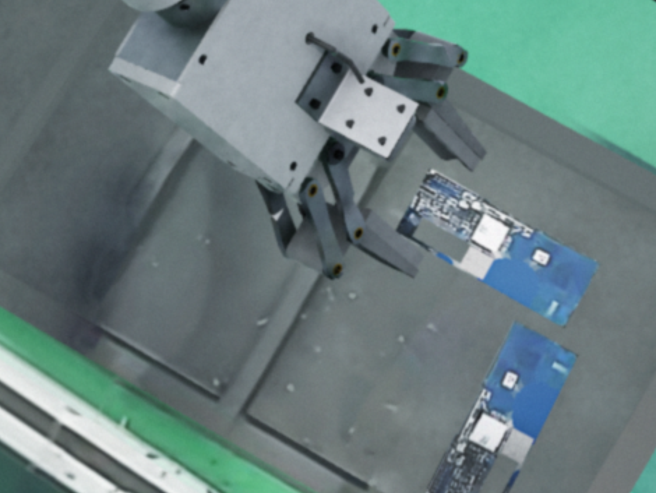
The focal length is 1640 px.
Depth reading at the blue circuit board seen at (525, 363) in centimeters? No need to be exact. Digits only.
81

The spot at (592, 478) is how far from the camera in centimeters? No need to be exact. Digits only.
80

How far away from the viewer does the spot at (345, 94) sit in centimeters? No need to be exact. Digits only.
70

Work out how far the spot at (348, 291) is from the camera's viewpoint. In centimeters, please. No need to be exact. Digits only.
83

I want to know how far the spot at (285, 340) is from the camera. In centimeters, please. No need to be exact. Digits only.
82

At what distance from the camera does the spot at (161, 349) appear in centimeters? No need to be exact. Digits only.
83

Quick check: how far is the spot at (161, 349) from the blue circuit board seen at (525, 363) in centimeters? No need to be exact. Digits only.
18

